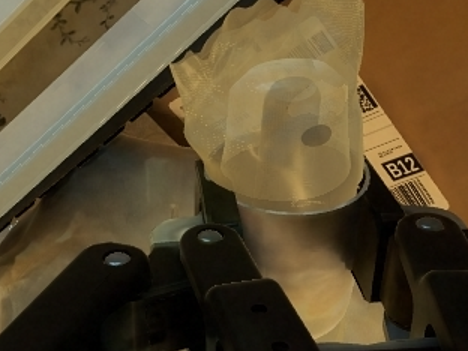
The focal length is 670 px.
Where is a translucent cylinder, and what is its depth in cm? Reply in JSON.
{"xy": [299, 143], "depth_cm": 13.9}
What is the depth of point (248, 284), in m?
0.106
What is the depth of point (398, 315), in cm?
13.6
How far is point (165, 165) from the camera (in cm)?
37.6
